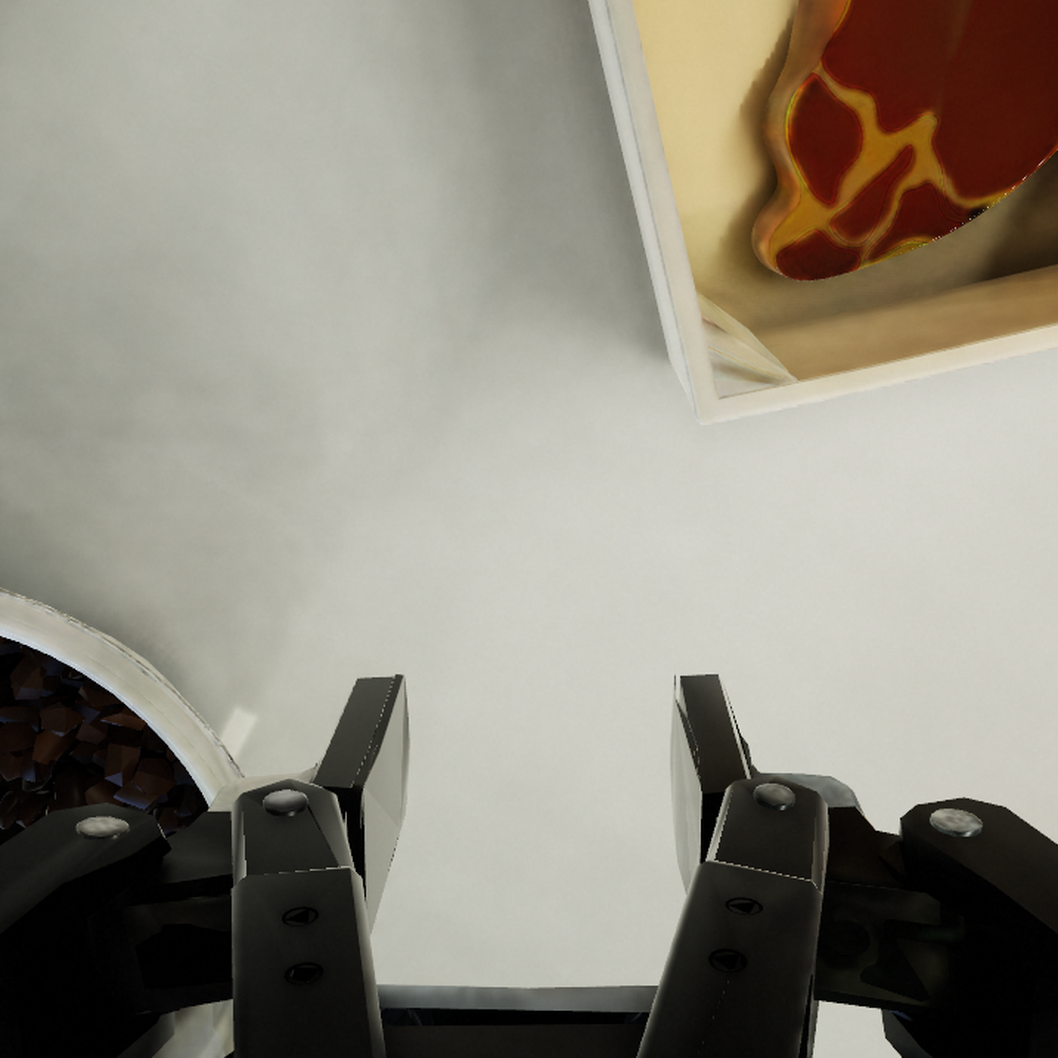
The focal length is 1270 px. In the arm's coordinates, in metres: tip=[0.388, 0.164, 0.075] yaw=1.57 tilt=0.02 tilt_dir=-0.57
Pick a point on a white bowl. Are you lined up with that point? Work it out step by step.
White bowl: at (50, 630)
Spot straight below the gripper: (554, 505)
Offset right in the image ≈ -0.097 m
Offset up in the image ≈ -0.008 m
Image right, in the arm's axes = (cos(yaw), sin(yaw)) = (cos(1.57), sin(1.57)) = (0.001, 1.000)
Image up, in the arm's axes = (-sin(yaw), cos(yaw)) = (-1.000, 0.001)
Move = offset right * image right + offset up * image up = -0.097 * (0.001, 1.000) + (-0.008) * (-1.000, 0.001) = (0.008, -0.097) m
Target = tip + move = (0.388, 0.164) + (0.008, -0.097) = (0.396, 0.067) m
Length of the move = sqrt(0.008^2 + (-0.097)^2) = 0.097 m
Lined up (within 0.02 m)? 0.097 >= 0.02, so no
